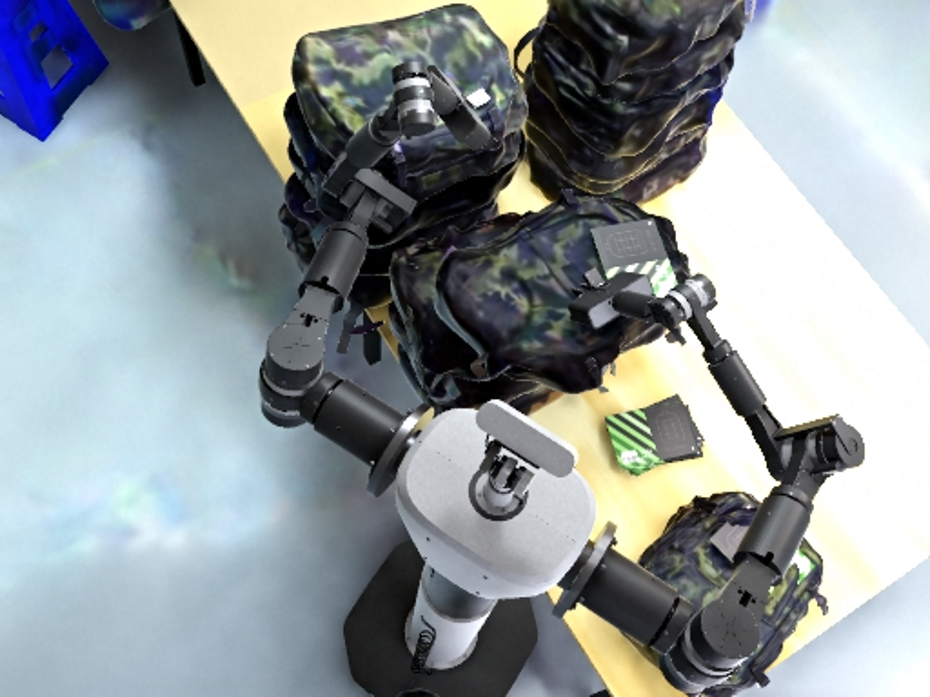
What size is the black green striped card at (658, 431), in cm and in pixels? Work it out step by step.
Actual span ≈ 20.2 cm
Edges: (612, 442), (690, 425)
Apparent span = sqrt((690 - 612)^2 + (442 - 425)^2) = 80 px
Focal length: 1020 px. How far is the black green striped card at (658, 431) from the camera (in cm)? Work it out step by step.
Depth = focal length * actual span / apparent span = 1020 * 20.2 / 80 = 257.6 cm
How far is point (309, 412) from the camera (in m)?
1.673
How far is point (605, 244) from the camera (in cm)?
207.1
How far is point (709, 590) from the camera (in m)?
2.259
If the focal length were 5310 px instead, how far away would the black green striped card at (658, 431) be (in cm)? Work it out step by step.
Depth = focal length * actual span / apparent span = 5310 * 20.2 / 80 = 1340.8 cm
